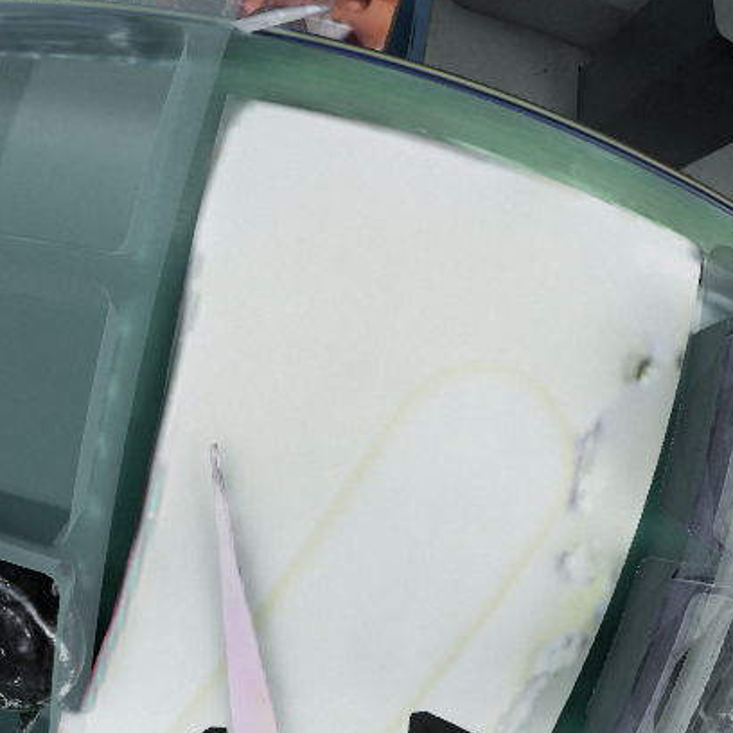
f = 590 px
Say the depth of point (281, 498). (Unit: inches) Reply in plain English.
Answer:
The image puts point (281, 498) at a depth of 5 in.
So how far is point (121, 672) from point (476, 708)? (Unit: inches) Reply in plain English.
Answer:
The direct distance between point (121, 672) and point (476, 708) works out to 4 in.
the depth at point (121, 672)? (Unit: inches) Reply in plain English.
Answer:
Seen from the camera, point (121, 672) lies at a depth of 5 in.
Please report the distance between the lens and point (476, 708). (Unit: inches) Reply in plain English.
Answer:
Point (476, 708) lies at roughly 5 in from the camera.
